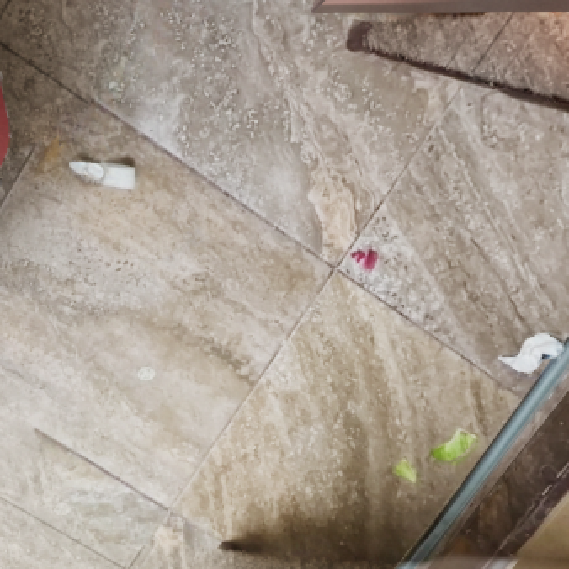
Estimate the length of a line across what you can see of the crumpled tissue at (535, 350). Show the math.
True size ≈ 7.4 cm
Endpoints: (513, 367), (553, 338)
Size in pixels = sqrt((553 - 513)^2 + (367 - 338)^2) = 49 px
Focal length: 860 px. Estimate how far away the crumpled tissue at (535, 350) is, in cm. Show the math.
Depth = focal length * true size / size in pixels = 860 * 7.4 / 49 = 129.9 cm
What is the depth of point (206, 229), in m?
1.30
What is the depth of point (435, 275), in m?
1.33
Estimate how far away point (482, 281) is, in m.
1.33
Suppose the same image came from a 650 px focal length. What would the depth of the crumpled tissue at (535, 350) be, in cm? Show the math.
Depth = focal length * true size / size in pixels = 650 * 7.4 / 49 = 98.2 cm
